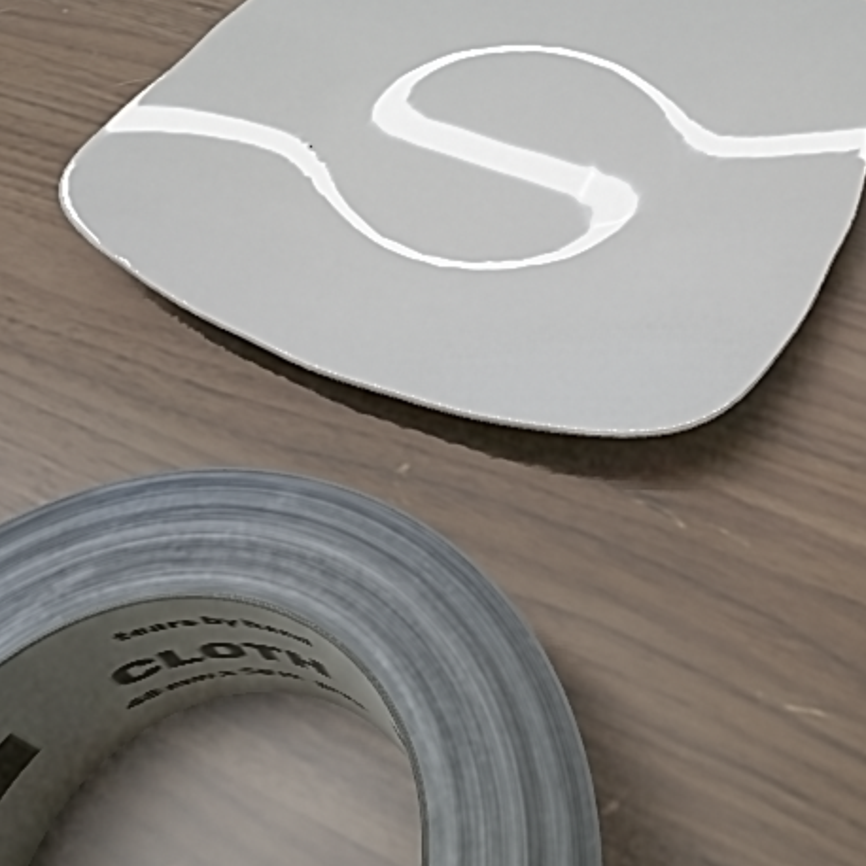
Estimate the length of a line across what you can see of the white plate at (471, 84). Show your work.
Real span ≈ 21.5 cm
Edge pixels: (151, 83), (841, 244)
Span in the image = √((841 - 151)² + (244 - 83)²) = 709 px
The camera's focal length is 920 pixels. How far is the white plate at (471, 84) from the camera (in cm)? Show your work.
Depth = focal length · real span / span in the image = 920 · 21.5 / 709 = 27.9 cm
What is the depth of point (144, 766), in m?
0.19
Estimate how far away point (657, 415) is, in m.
0.21
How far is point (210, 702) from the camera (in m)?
0.20
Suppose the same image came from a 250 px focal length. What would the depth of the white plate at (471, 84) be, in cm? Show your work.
Depth = focal length · real span / span in the image = 250 · 21.5 / 709 = 7.6 cm
